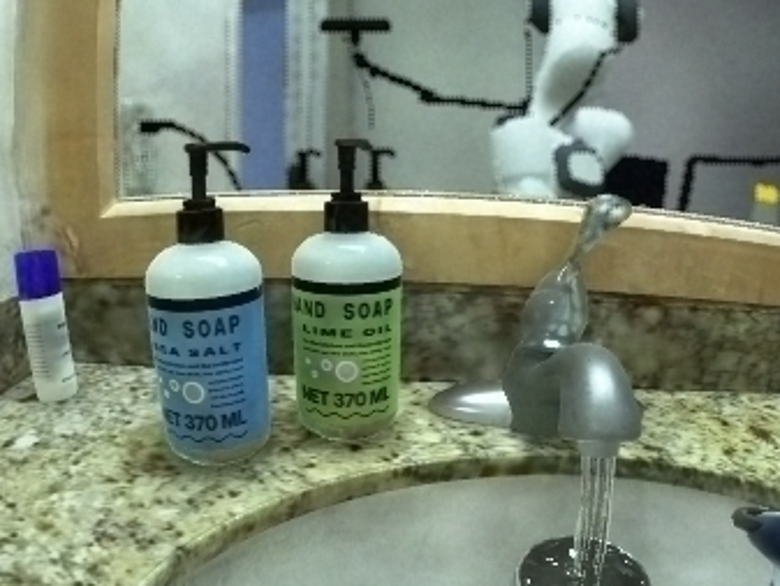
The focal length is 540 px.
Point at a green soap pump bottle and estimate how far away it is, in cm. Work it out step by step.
Location: (339, 383)
Edges: (347, 233), (347, 440)
Apparent span = 440 − 233 = 207 px
Physical span ≈ 12.4 cm
Depth = focal length × physical span / apparent span = 540 × 12.4 / 207 = 32.3 cm
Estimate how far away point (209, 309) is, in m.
0.268
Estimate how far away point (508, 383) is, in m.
0.363
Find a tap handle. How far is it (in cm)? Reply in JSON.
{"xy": [556, 295], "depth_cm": 33.1}
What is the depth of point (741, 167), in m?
0.359
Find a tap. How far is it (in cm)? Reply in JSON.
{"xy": [591, 411], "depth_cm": 23.5}
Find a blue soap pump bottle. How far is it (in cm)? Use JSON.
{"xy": [223, 376], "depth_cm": 28.3}
